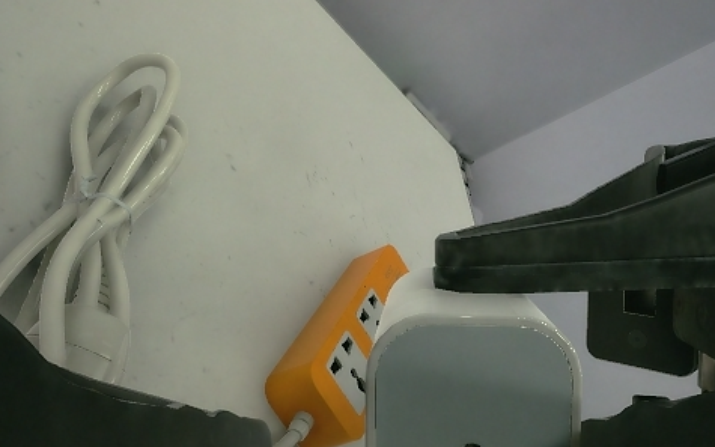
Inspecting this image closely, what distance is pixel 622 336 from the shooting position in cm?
21.3

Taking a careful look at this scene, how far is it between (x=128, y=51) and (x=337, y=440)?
232 mm

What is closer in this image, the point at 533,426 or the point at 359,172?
the point at 533,426

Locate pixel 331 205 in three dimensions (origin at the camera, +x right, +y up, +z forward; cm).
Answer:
(-1.9, 1.3, 43.2)

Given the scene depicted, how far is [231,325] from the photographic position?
0.294 m

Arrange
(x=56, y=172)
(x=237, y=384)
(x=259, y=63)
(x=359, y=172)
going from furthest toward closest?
(x=359, y=172) > (x=259, y=63) > (x=237, y=384) > (x=56, y=172)

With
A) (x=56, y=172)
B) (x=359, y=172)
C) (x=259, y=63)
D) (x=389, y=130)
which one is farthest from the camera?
(x=389, y=130)

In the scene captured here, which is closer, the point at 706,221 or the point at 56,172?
the point at 706,221

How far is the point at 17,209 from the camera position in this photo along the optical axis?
227mm

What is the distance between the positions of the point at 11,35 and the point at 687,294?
0.285 m

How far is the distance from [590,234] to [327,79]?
18.21 inches

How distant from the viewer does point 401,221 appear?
0.529 metres

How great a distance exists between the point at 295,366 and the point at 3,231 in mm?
140

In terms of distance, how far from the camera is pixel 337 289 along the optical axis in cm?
37.3

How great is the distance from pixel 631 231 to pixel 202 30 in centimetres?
35.7

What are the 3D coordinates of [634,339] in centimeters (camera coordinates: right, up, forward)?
(10.5, -4.4, 20.9)

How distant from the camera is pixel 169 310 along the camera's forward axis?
266 millimetres

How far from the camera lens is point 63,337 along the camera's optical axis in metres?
0.170

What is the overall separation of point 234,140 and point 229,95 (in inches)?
1.43

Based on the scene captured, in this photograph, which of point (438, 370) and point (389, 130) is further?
point (389, 130)

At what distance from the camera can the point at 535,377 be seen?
0.070m

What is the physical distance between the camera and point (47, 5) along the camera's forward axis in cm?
28.3

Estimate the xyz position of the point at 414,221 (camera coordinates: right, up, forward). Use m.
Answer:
(0.057, 0.001, 0.557)
